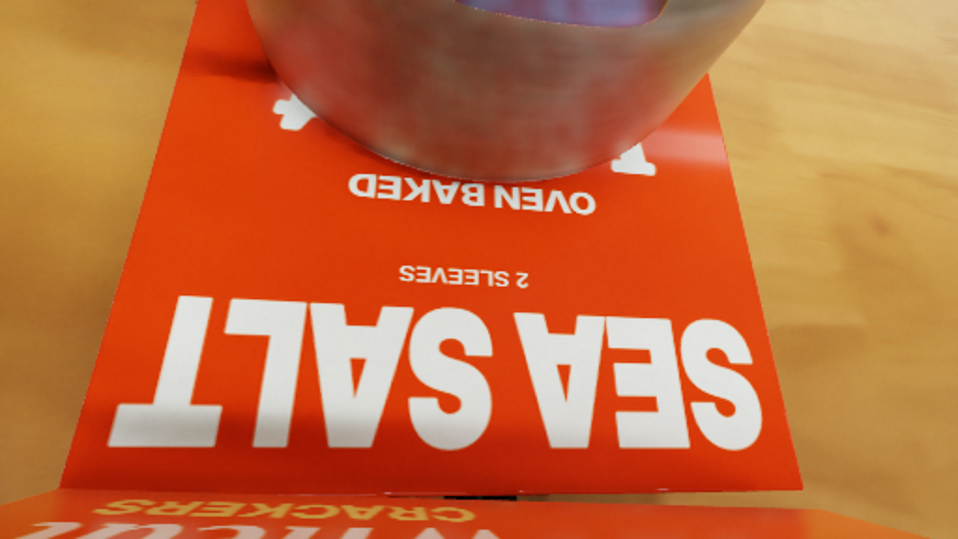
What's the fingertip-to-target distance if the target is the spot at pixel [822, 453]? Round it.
I'd put it at 0.12 m.
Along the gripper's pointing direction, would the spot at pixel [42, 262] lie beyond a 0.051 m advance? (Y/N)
N
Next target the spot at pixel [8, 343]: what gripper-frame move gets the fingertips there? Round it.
Go 0.13 m to the left, 0.02 m up and 0.02 m forward.
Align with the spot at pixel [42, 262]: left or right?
Left.
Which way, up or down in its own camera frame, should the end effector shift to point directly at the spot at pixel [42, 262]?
Move the hand up.
